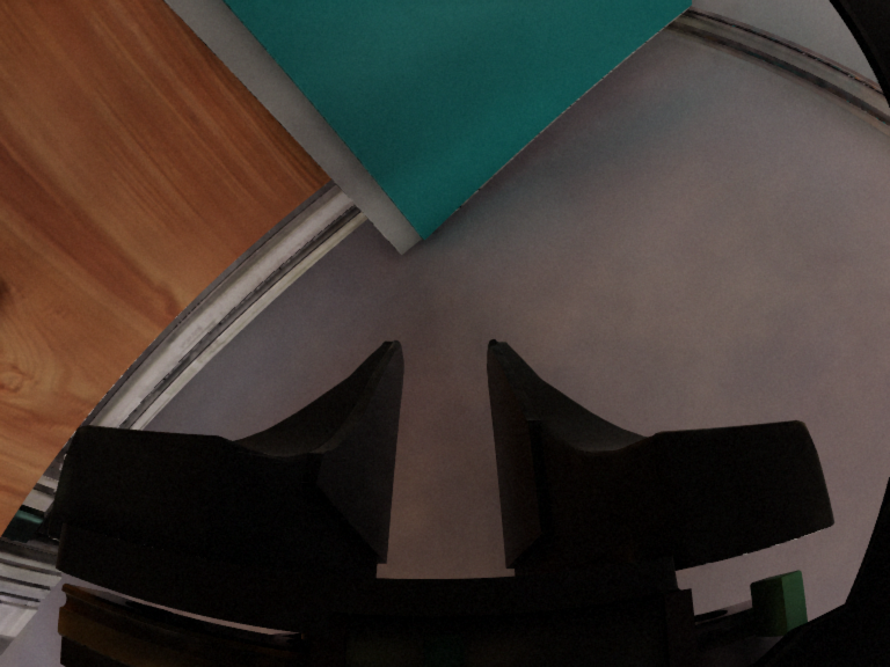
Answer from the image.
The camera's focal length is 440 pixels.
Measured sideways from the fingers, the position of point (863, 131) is 32.6 cm to the right.
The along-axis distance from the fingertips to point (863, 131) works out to 16.4 cm.
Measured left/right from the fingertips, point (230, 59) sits 8.5 cm to the left.
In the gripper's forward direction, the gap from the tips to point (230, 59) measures 8.6 cm.
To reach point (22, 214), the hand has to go left.
